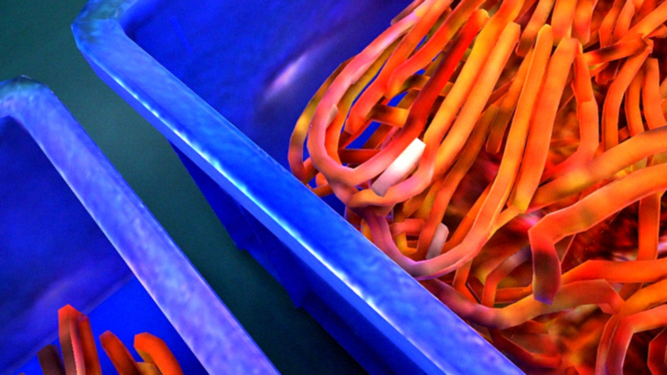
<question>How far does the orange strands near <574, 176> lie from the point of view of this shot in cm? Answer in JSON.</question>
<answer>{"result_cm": 24.6}</answer>
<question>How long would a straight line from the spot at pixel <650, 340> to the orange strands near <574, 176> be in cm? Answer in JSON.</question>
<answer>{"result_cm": 6.6}</answer>
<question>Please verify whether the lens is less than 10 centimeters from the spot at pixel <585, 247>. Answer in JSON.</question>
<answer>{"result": false}</answer>
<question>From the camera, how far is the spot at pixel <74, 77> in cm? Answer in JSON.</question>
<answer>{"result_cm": 47.4}</answer>
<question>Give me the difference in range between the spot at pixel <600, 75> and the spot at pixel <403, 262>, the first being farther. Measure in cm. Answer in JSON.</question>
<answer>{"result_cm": 4.3}</answer>
